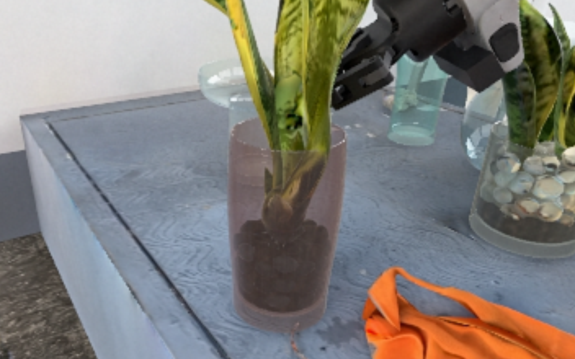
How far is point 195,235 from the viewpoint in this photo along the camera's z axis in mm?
654

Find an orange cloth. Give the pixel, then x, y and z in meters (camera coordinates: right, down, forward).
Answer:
[513, 343], at (0.202, 0.152, 0.493)

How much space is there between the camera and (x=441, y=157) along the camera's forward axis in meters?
0.956

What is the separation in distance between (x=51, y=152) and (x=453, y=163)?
71.6cm

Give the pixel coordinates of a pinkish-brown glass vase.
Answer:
(286,195)

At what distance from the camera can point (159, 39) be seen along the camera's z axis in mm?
1196

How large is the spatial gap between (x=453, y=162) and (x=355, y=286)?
0.438 metres

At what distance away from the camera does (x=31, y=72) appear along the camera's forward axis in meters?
1.047

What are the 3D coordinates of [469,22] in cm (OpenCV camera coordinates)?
(14.9, -13.2, 46.1)

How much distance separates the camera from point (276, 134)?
1.509 ft

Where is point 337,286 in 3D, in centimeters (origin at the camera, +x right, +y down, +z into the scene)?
(5.2, 12.2, 57.9)

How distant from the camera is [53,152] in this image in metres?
0.881

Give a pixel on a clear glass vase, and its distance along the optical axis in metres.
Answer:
(548, 209), 0.636 metres

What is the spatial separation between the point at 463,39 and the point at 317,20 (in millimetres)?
195

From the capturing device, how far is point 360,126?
1093 mm

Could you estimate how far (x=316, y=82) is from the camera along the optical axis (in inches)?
14.89
